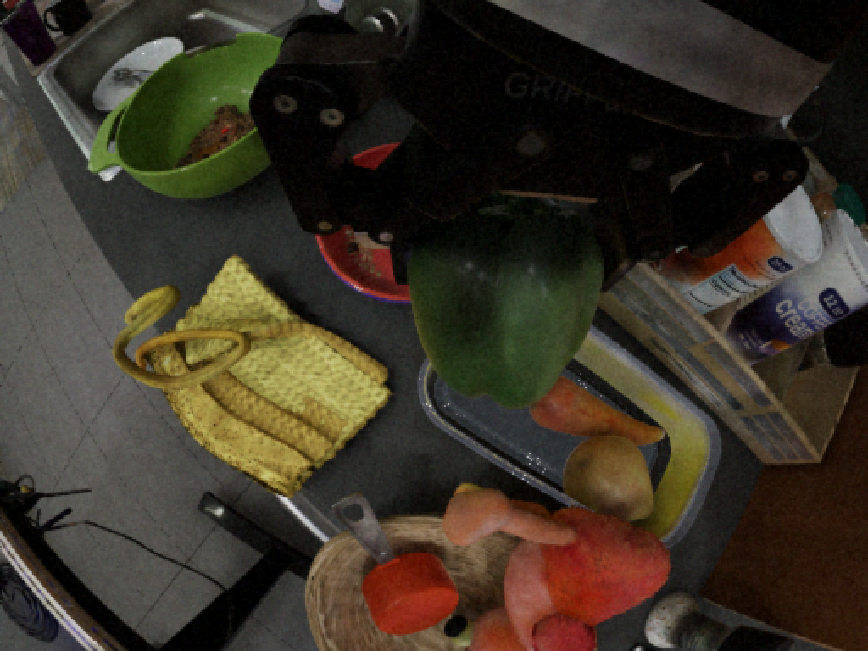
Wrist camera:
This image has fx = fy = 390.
Test item: indicate whether the yellow cloth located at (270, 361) is located left or right of the gripper.

left

Test item: indicate whether the red utensil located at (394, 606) is located left or right of the gripper.

left

How far ahead of the fingertips, along the gripper's axis, is the yellow cloth, in inches?

4.7

From what the wrist cam shows, up or down to be dead-on the yellow cloth?

down

